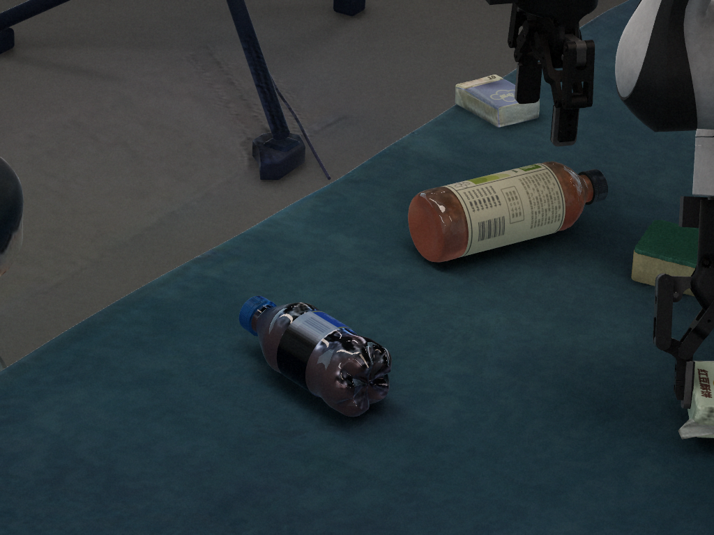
(1) So how far away from us is the drink bottle at (512, 213) in this picture? In feet, please. Use a full sentence.
Solution: Measured from the camera, the drink bottle at (512, 213) is 6.7ft away.
(2) Ranking the surface at (435, 154) and the surface at (123, 332) by distance from the camera, which comes out farther? Use a full sentence.
Solution: Out of the surface at (435, 154) and the surface at (123, 332), the one further from the camera is the surface at (435, 154).
(3) please estimate depth for the surface at (583, 450)
In feet, please. Use a full sentence.
Solution: From the look of it, the surface at (583, 450) is 5.9ft from the camera.
(4) Where along the depth axis is the surface at (158, 353), counting from the camera? In feet, please. Use a full sentence.
Solution: From the look of it, the surface at (158, 353) is 6.3ft from the camera.
(5) I want to know how far the surface at (411, 163) is from the camera. In feet, please. Use a full sentence.
Solution: The depth of the surface at (411, 163) is 7.3ft.
(6) Is the surface at (483, 282) less than 10ft out from the lens?
Solution: yes
